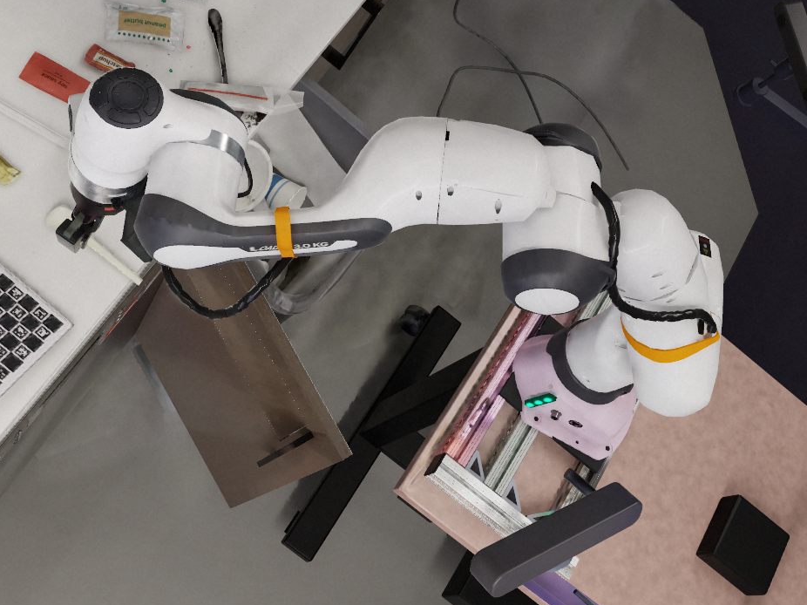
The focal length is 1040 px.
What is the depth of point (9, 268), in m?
1.345
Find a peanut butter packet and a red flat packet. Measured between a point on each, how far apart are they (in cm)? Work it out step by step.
Peanut butter packet: at (168, 33), depth ≈ 151.1 cm
Red flat packet: at (38, 66), depth ≈ 143.4 cm
Gap across the image ≈ 17.7 cm
Depth gap = 151.1 - 143.4 = 7.7 cm
Straight-line distance = sqrt(gap across the image^2 + depth gap^2) = sqrt(17.7^2 + 7.7^2) = 19.3 cm
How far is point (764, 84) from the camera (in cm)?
161.4
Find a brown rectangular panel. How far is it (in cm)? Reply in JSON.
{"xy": [253, 438], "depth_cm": 178.0}
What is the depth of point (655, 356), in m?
1.293
